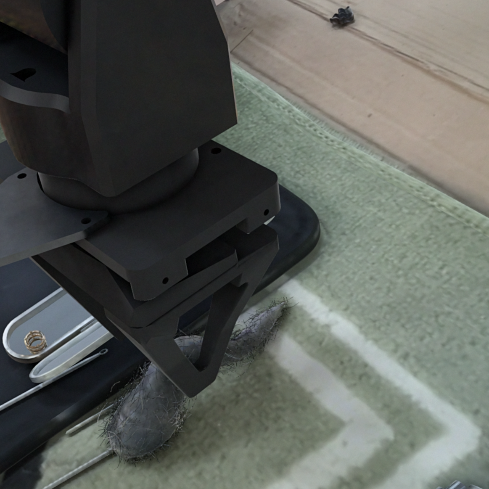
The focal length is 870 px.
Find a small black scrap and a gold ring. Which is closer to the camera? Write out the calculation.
Small black scrap: pixel (344, 13), depth ≈ 58.8 cm
Gold ring: pixel (27, 342), depth ≈ 42.4 cm
Depths: 42.4 < 58.8
Closer to the camera: gold ring
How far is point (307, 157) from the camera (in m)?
0.52
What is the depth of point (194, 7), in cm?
25.4
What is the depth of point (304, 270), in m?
0.45
